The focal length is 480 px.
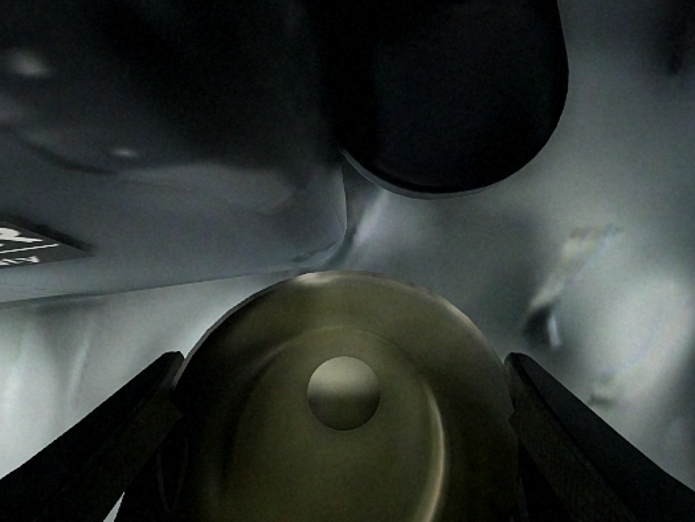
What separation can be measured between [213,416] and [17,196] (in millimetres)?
56

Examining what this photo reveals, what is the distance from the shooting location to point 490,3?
8.12 inches

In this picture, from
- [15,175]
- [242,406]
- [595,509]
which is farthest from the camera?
[242,406]

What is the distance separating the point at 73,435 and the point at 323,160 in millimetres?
91

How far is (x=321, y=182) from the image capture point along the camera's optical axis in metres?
0.136

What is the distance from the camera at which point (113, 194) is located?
0.098 m

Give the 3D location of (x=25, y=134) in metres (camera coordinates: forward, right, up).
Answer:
(0.072, -0.047, 0.018)

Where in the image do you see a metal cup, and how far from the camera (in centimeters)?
(367, 453), 12.6 centimeters

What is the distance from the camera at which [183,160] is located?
8.8 centimetres

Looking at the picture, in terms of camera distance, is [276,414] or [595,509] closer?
[595,509]

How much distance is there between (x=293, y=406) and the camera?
13.1 centimetres

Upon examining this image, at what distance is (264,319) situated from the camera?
92 millimetres

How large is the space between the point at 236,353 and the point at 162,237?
0.053 m

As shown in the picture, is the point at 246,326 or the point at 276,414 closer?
the point at 246,326

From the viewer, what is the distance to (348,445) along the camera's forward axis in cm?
13.2

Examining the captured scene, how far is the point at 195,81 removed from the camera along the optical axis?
0.070 m

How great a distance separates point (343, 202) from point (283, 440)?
0.091 meters

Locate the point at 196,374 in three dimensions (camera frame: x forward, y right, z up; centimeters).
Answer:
(8.5, -2.7, -2.1)
